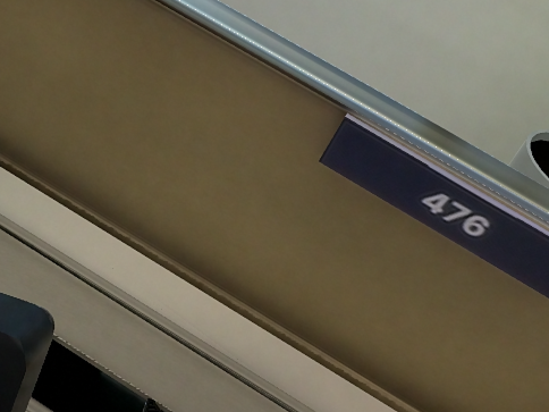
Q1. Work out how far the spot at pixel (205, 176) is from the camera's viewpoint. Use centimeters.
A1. 55.3 cm

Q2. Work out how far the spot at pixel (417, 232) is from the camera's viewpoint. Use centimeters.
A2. 49.1 cm

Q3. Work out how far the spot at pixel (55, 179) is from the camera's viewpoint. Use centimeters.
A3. 65.1 cm

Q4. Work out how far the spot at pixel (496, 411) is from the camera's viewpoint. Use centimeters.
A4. 58.0 cm

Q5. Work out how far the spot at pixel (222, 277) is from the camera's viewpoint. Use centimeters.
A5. 63.1 cm

